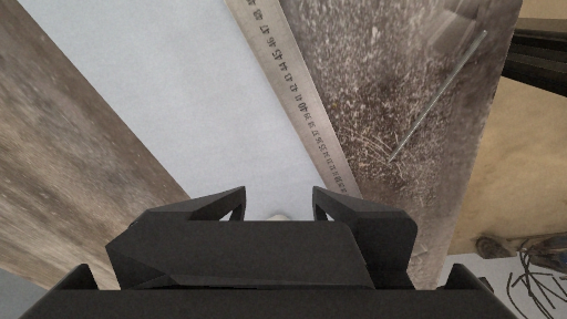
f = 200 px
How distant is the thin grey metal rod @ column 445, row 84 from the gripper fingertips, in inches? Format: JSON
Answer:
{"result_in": 6.7}
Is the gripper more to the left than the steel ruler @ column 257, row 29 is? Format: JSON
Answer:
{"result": false}
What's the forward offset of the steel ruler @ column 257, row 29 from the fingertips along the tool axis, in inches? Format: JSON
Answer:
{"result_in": 2.2}
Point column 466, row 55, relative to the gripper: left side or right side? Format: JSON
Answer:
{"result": "right"}
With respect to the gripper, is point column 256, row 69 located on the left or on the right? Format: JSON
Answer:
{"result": "left"}
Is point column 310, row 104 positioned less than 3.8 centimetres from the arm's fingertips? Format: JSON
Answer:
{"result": false}
